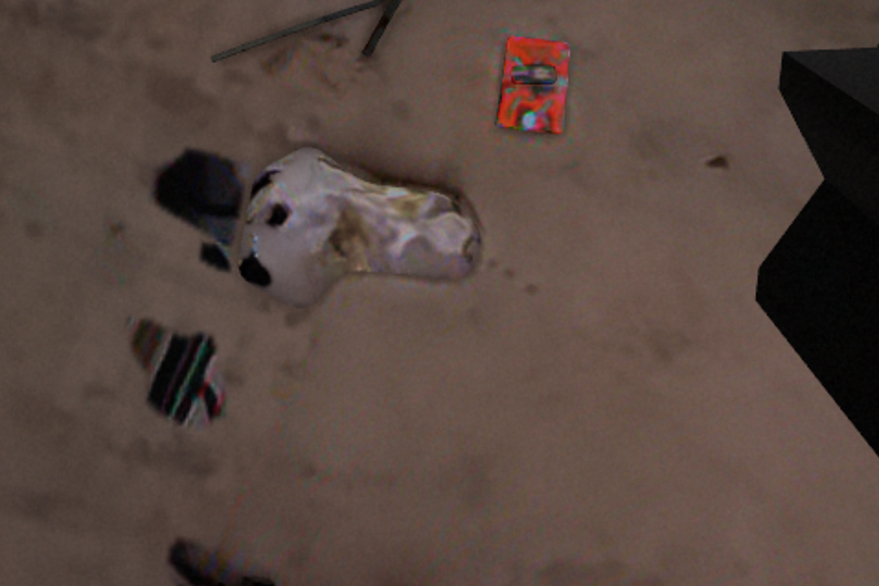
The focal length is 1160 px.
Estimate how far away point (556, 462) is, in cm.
81.8
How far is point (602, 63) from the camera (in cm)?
84.5
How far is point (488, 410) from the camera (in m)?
0.815
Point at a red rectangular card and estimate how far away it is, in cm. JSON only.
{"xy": [536, 70], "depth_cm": 82.6}
